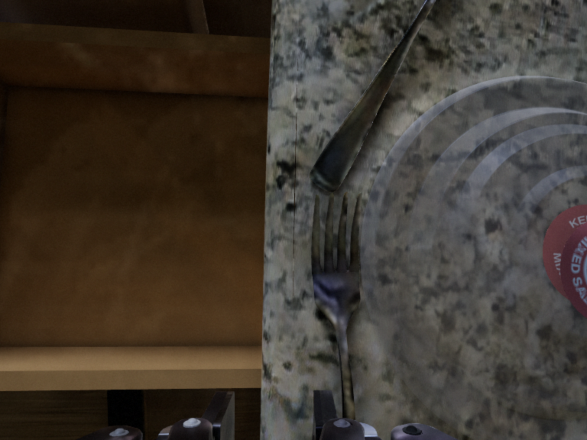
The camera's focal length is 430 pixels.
move to pixel (583, 35) in tool frame = 18.7 cm right, 19.9 cm up, 7.9 cm forward
fingertip approach distance pixel (23, 218) = 20.6 cm
offset from gripper axis to pixel (23, 218) = 23.3 cm left, 9.8 cm up
